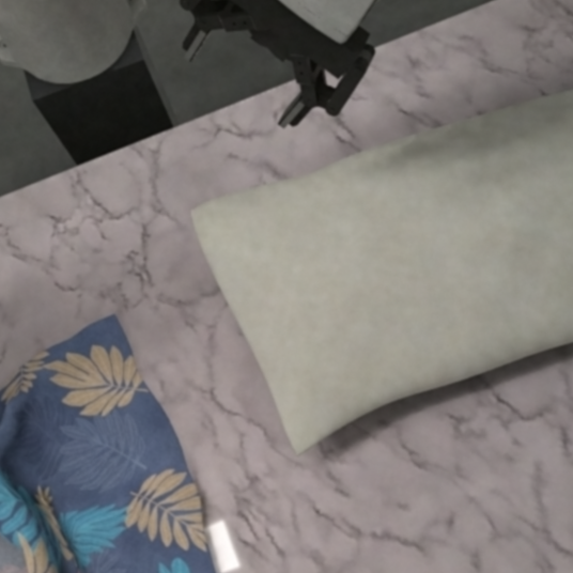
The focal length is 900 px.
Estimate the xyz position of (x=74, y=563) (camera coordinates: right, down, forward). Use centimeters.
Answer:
(-20.4, 26.7, 85.2)

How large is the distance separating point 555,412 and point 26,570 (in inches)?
21.01

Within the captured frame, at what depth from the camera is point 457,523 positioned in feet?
2.75

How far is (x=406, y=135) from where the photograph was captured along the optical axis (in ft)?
3.23

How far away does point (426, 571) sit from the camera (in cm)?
82.6

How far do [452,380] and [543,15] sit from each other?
452mm

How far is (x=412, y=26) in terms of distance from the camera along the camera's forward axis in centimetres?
190.1

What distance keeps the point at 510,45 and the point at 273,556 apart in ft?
1.99

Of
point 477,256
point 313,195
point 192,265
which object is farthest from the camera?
point 192,265

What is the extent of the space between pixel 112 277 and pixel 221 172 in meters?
0.17

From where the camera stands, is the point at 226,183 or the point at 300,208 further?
the point at 226,183

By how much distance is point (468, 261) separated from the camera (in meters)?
0.82

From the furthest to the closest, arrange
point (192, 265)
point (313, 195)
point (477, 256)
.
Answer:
point (192, 265), point (313, 195), point (477, 256)

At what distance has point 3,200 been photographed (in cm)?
101.0

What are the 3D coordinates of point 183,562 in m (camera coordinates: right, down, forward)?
(-0.098, 0.263, 0.846)

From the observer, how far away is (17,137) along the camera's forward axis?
1914 mm

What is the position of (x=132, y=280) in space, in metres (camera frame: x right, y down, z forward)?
(-0.165, -0.006, 0.959)

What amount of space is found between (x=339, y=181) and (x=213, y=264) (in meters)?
0.15

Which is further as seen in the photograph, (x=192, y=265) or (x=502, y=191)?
(x=192, y=265)

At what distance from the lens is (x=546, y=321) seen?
0.81 metres

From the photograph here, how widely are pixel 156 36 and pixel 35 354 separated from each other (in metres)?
1.19

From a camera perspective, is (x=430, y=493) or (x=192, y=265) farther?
(x=192, y=265)

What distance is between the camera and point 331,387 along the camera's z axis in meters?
0.81
